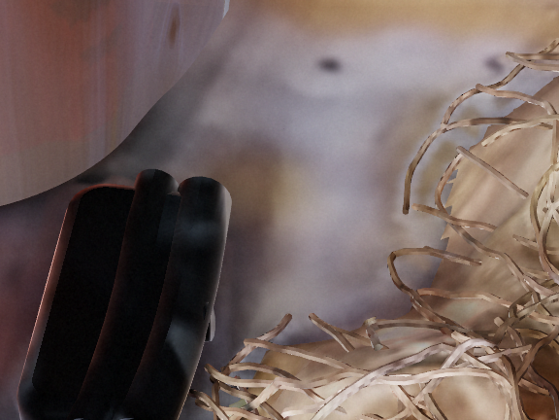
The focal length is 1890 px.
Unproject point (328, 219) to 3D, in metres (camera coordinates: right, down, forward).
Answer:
(0.016, 0.003, 0.610)

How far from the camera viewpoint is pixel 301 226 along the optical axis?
0.608 m

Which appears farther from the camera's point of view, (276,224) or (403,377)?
(276,224)

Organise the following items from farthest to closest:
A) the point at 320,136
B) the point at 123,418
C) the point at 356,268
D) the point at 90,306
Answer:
the point at 320,136 → the point at 356,268 → the point at 90,306 → the point at 123,418

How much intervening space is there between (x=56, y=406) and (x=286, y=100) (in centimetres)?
18.0

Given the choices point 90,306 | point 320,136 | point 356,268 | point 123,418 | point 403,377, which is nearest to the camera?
point 403,377

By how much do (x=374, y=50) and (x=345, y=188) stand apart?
77mm

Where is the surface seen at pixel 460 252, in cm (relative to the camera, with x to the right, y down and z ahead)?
(5.5, 1.3, 57.6)

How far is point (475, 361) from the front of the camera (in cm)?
45.6

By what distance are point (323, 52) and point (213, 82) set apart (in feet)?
0.137

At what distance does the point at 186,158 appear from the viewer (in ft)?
2.089

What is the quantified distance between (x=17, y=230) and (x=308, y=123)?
0.353 ft

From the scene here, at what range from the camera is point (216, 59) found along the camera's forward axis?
2.228 feet

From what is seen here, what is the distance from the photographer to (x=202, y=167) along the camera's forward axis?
2.077 feet

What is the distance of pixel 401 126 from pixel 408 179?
0.103 feet

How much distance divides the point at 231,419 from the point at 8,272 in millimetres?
108

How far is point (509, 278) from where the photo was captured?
501 mm

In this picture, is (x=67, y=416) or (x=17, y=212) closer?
(x=67, y=416)

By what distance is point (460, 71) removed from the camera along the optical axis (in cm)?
66.7

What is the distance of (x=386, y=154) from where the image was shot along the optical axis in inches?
24.95

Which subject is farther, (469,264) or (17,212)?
(17,212)

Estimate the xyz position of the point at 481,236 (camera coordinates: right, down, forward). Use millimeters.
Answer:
(60, 8, 562)

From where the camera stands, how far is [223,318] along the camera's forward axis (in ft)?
1.897
